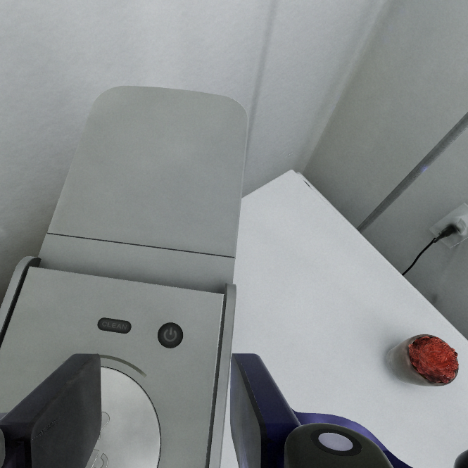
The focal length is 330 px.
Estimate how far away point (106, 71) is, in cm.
45.4
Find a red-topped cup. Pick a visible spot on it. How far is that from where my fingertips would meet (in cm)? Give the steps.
Where the fingertips would meet: pixel (165, 390), depth ~ 8.7 cm
Red-topped cup: pixel (443, 367), depth ~ 37.0 cm
Ahead = object depth - fingertip depth = 37.0 - 8.7 = 28.3 cm
Right of the fingertips ~ 29.6 cm
Down from the fingertips ~ 7.8 cm
Straight-line distance = sqrt(ahead**2 + right**2 + down**2) = sqrt(28.3**2 + 29.6**2 + 7.8**2) = 41.7 cm
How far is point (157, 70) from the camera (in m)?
0.497
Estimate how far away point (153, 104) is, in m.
0.222
